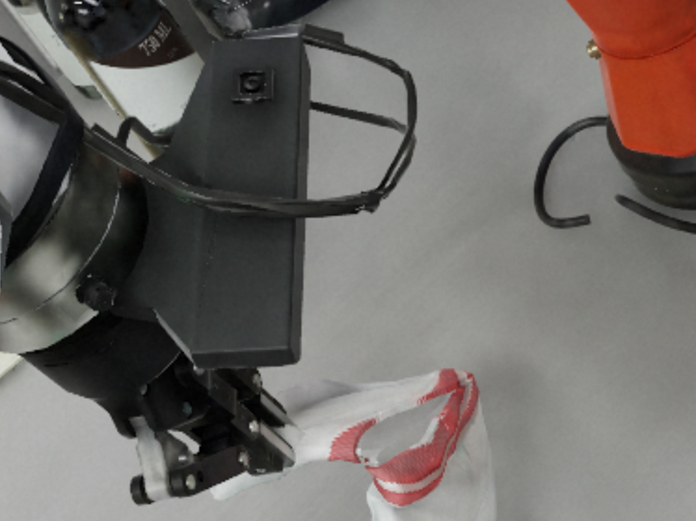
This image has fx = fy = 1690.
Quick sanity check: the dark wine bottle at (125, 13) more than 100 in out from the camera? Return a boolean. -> False
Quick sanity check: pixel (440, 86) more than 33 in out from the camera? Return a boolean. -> True
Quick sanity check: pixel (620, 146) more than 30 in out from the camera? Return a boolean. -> True
